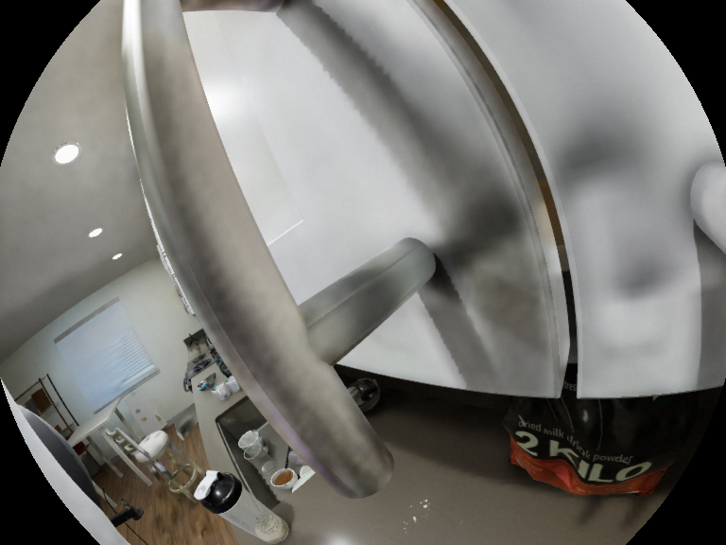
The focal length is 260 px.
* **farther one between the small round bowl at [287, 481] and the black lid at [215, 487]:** the small round bowl
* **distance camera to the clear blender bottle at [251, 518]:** 299 mm
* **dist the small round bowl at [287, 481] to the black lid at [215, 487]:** 512 mm
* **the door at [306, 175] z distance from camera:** 62 mm
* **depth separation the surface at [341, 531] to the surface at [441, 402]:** 259 mm
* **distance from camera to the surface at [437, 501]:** 330 mm
